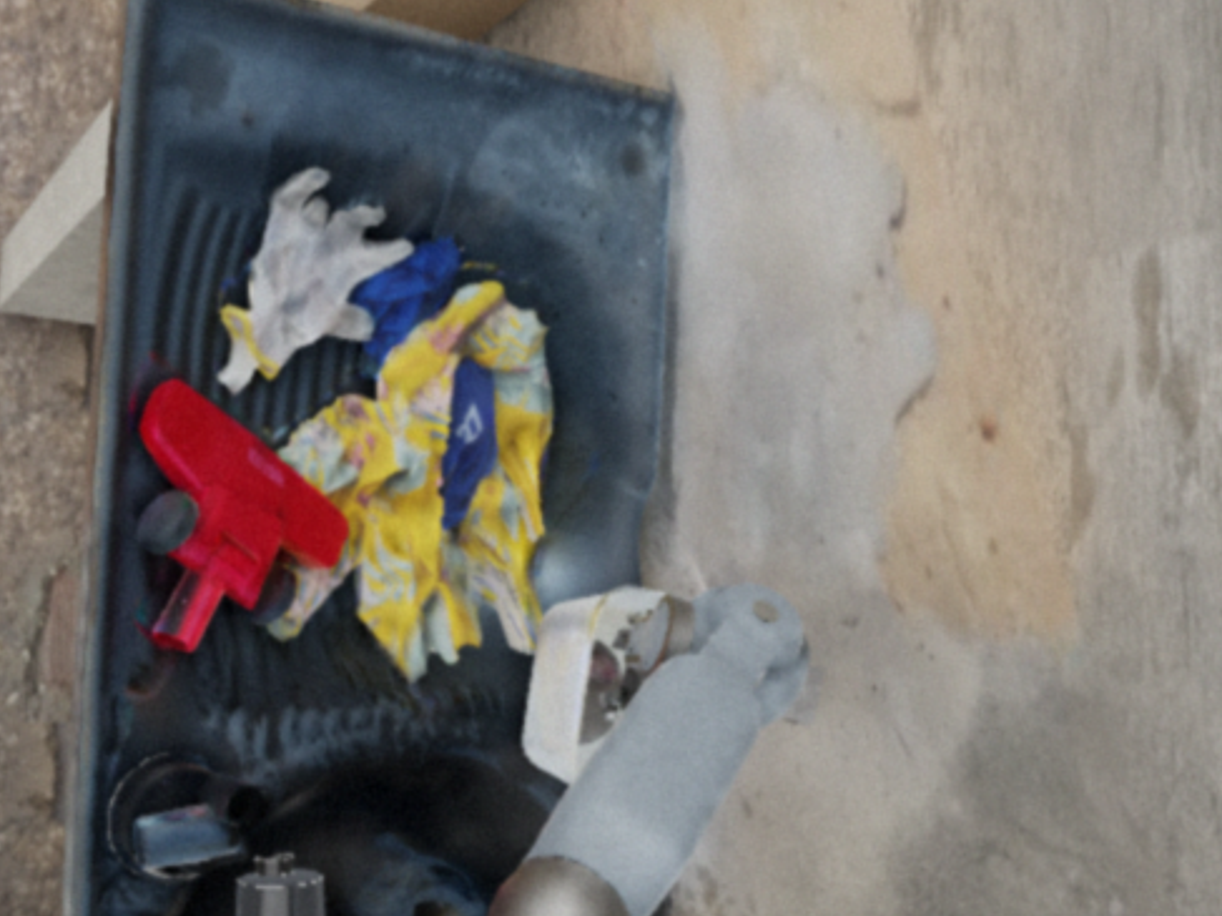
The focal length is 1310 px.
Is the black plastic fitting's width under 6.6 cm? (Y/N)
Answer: N.
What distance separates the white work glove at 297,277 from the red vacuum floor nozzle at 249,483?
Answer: 19.0 cm.
